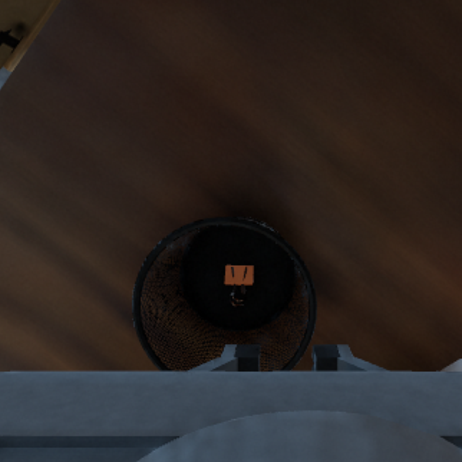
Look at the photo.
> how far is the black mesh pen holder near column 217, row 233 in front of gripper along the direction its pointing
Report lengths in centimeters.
13.1 cm
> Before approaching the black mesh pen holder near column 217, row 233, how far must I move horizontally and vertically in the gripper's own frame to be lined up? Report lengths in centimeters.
4.4 cm to the left, 3.8 cm up
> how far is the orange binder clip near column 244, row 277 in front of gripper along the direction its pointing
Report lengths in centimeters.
12.3 cm
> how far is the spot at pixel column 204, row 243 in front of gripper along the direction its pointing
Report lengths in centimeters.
13.1 cm
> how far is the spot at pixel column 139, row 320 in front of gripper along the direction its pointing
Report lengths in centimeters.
3.5 cm
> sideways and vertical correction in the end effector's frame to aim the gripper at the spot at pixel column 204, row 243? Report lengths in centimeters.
5.3 cm to the left, 3.1 cm up
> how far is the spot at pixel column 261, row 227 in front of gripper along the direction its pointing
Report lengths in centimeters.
3.5 cm
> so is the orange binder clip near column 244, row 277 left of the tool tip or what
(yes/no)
yes
